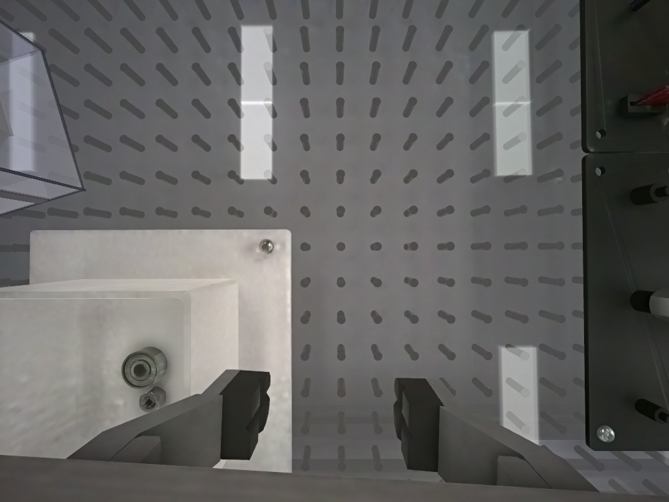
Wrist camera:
| line length the metal ring at pixel <136, 363> to the small metal nut at pixel <153, 393> (cm) | 2.2 |
| the surface at <57, 248> → the surface at <585, 12> length (cm) | 39.0 |
| the surface at <664, 178> → the surface at <660, 189> length (cm) | 2.6 |
